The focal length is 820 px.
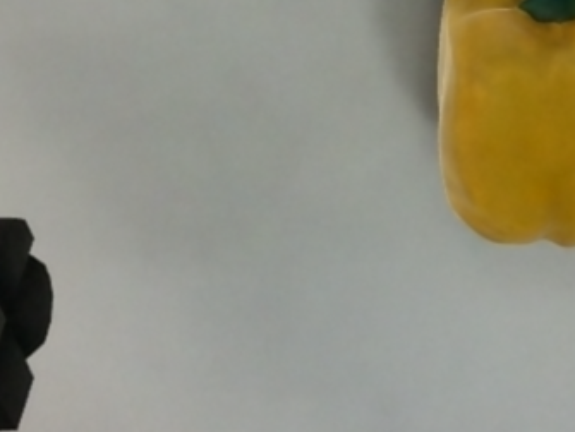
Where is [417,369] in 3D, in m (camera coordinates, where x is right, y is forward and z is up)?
(0.059, 0.373, -0.069)

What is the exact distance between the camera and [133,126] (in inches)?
11.89

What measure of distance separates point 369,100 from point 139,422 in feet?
0.70

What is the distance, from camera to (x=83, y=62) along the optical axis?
0.942ft

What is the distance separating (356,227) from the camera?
0.32m

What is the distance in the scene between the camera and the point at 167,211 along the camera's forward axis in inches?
12.85

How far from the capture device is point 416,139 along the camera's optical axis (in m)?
0.29

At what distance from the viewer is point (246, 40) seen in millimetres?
276

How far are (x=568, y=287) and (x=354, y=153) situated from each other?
0.362ft

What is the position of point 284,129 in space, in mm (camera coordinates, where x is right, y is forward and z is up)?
(-1, 297, 31)

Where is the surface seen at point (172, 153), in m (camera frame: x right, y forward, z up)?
(-0.042, 0.308, 0.023)

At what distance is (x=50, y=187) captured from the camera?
32.4cm

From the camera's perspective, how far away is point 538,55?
0.675 ft

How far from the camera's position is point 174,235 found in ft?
1.10
